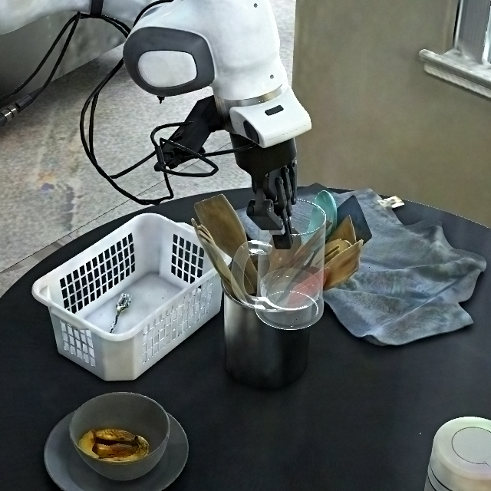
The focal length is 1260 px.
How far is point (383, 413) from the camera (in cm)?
186.6
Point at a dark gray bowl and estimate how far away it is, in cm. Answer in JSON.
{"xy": [102, 416], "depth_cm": 178.3}
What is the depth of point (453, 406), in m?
1.881
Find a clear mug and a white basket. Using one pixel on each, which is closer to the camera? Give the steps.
Clear mug: pixel (282, 278), depth ~ 161.9 cm
White basket: pixel (92, 347), depth ~ 196.6 cm
Depths: 161.9 < 196.6
Answer: clear mug
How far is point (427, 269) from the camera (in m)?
2.117
